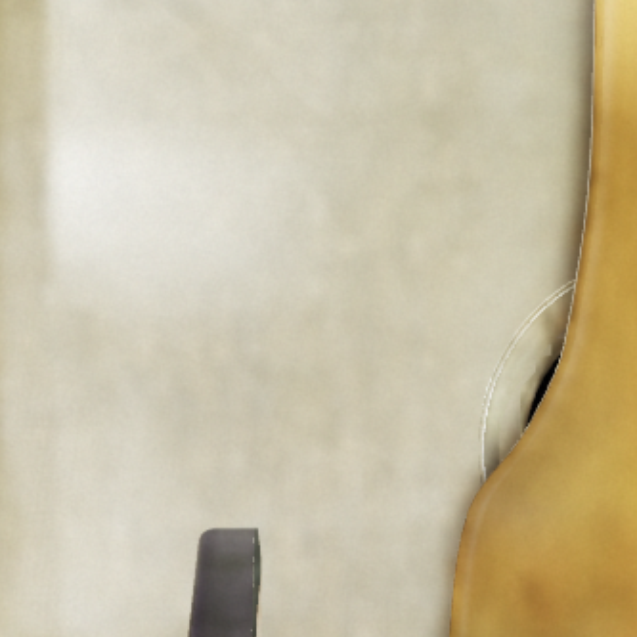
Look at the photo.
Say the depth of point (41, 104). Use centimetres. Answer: 38
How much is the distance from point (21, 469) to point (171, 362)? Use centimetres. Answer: 5
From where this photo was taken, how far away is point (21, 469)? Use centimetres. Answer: 37
